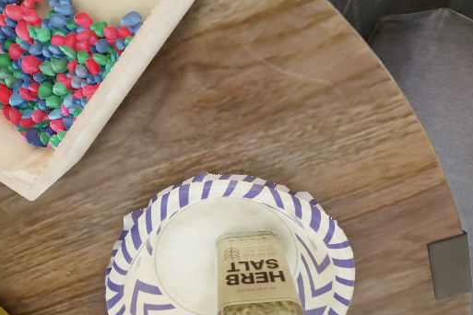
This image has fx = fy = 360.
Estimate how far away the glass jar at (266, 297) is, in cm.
18.4
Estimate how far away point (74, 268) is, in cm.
25.4
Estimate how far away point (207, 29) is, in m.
0.203
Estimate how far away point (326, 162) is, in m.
0.229
